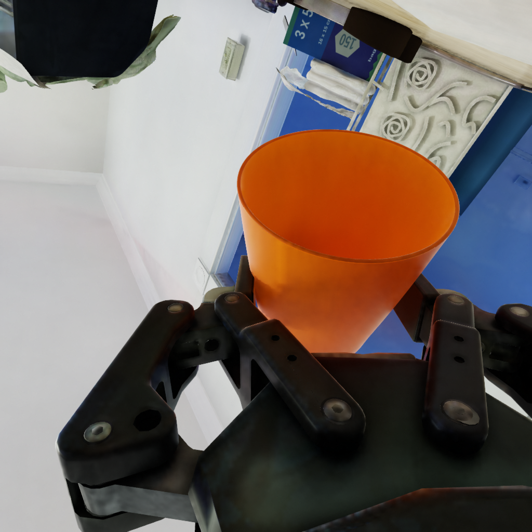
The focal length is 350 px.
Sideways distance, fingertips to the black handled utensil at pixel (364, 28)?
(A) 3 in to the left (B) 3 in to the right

(B) 3 in to the right

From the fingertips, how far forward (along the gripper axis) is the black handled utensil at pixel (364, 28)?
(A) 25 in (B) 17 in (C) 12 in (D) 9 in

(C) 12 in

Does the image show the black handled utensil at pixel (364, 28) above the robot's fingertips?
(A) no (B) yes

(B) yes

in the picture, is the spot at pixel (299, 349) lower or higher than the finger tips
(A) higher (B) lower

(B) lower

